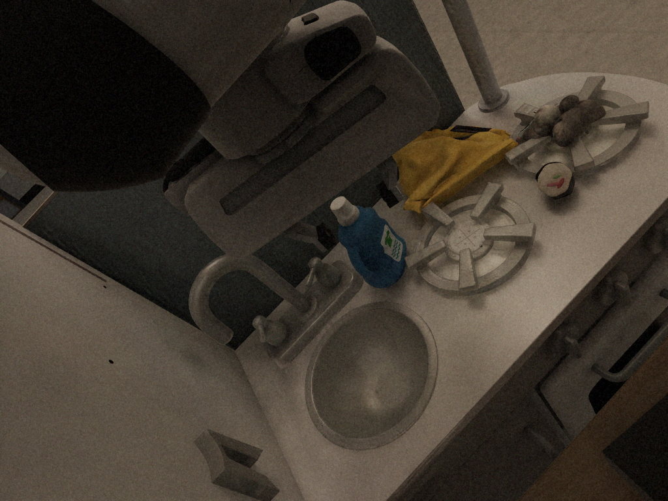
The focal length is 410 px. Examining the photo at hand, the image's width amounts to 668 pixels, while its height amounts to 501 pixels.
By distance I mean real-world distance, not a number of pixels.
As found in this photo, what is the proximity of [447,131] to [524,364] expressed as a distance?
0.334 m

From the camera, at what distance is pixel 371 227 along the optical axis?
0.431 meters

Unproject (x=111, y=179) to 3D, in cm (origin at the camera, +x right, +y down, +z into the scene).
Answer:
(-7.6, -2.4, 13.9)

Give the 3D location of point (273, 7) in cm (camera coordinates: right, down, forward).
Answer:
(-2.3, -9.0, 15.2)

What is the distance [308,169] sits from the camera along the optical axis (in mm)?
299

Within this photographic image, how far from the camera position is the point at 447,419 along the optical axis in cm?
36.3

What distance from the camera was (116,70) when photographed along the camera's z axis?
0.368ft

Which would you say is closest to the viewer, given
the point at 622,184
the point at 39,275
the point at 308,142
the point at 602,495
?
the point at 602,495

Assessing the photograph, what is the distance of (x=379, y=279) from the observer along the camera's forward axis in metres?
0.456

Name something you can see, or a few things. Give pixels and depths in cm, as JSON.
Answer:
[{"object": "faucet spout", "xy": [219, 267], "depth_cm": 41.9}, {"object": "knob", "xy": [612, 288], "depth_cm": 39.2}, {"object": "tap handle", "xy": [278, 330], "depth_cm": 50.0}, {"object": "yellow cloth", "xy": [434, 161], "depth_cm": 50.2}, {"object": "sink bowl", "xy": [378, 404], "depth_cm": 47.0}, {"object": "blue detergent bottle", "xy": [368, 250], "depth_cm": 43.7}]

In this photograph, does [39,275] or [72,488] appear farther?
[39,275]

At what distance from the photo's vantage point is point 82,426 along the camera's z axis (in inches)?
10.00

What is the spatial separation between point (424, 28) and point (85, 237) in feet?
1.524

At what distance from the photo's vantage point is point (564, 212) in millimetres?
414

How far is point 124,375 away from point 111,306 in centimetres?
10.1

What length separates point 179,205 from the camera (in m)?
0.315

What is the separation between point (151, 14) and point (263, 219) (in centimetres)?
20.7

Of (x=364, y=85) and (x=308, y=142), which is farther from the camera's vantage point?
(x=308, y=142)
